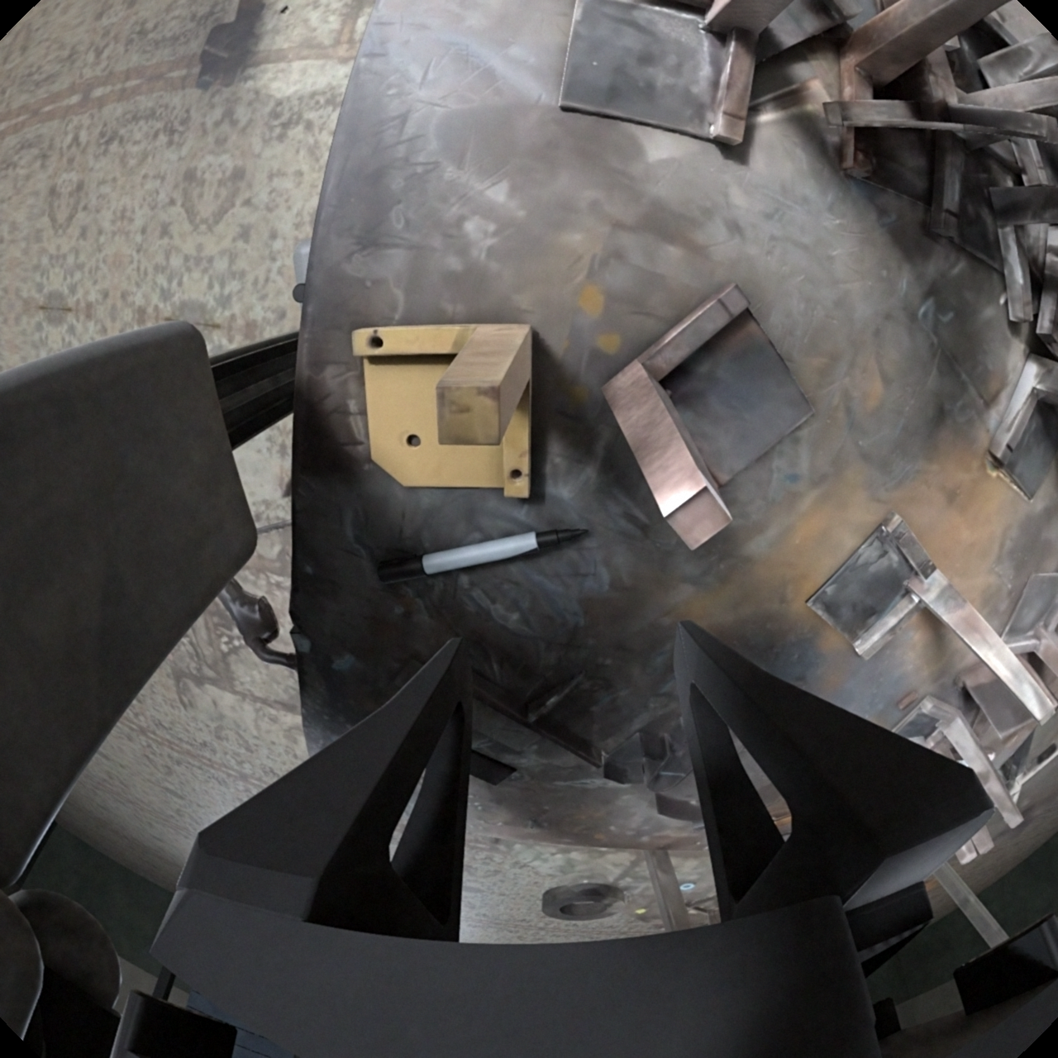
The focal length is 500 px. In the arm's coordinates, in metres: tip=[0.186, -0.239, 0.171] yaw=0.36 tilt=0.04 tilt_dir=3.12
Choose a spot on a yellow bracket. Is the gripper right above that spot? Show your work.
Yellow bracket: pixel (483, 401)
Spot straight below the gripper: (560, 403)
Gap right in the picture ≈ -0.018 m
Gap up in the picture ≈ 0.052 m
Picture right, in the arm's axes = (cos(yaw), sin(yaw)) = (cos(0.36), sin(0.36)) = (0.936, 0.352)
Picture up, in the arm's axes = (-sin(yaw), cos(yaw)) = (-0.352, 0.936)
Move = gap right × picture right + gap up × picture up = -0.018 × (0.936, 0.352) + 0.052 × (-0.352, 0.936) = (-0.035, 0.042) m
Target = tip + move = (0.186, -0.239) + (-0.035, 0.042) = (0.151, -0.197) m
Length of the move = √((-0.035)² + 0.042²) = 0.055 m
Lined up (within 0.02 m)? 0.055 ≥ 0.02, so no
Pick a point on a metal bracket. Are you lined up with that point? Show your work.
Metal bracket: pixel (858, 607)
Spot straight below the gripper: (560, 403)
Gap right in the picture ≈ 0.267 m
Gap up in the picture ≈ -0.193 m
Picture right, in the arm's axes = (cos(yaw), sin(yaw)) = (cos(0.36), sin(0.36)) = (0.936, 0.352)
Picture up, in the arm's axes = (-sin(yaw), cos(yaw)) = (-0.352, 0.936)
Move = gap right × picture right + gap up × picture up = 0.267 × (0.936, 0.352) + (-0.193) × (-0.352, 0.936) = (0.318, -0.087) m
Target = tip + move = (0.186, -0.239) + (0.318, -0.087) = (0.504, -0.326) m
Length of the move = √(0.318² + (-0.087)²) = 0.330 m
Lined up (within 0.02 m)? 0.330 ≥ 0.02, so no
